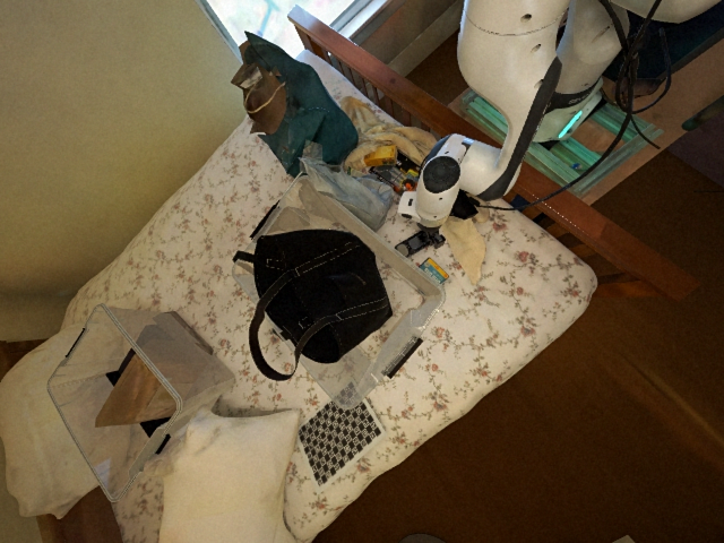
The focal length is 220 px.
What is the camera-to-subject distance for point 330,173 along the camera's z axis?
0.63 m

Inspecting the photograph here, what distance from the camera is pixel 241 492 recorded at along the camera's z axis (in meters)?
0.67

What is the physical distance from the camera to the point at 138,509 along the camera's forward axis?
97.1 centimetres

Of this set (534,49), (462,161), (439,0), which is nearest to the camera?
(534,49)

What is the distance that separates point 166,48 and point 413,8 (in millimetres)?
1436

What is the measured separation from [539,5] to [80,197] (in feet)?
6.15

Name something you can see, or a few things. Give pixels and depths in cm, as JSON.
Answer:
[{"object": "grey plastic bag", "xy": [369, 197], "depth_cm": 70.4}, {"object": "teal bag", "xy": [337, 130], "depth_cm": 74.3}, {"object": "clear bin", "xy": [187, 384], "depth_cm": 73.3}, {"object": "black tote bag", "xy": [308, 308], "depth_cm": 64.9}, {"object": "cream cloth", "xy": [370, 126], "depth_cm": 87.8}]

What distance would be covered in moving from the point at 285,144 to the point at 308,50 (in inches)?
27.57

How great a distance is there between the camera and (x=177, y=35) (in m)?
0.93

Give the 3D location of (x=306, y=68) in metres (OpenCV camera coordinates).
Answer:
(-0.166, -0.603, 0.665)

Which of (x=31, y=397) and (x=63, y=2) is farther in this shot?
(x=31, y=397)

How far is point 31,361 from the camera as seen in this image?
0.99 metres

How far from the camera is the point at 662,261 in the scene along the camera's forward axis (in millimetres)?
528

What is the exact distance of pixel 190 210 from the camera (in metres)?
1.04

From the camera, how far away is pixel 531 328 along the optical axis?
26.54 inches

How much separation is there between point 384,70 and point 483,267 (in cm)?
76.4

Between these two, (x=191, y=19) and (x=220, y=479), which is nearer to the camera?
(x=220, y=479)

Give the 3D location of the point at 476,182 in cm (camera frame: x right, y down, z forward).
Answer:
(23.8, -18.4, 46.5)
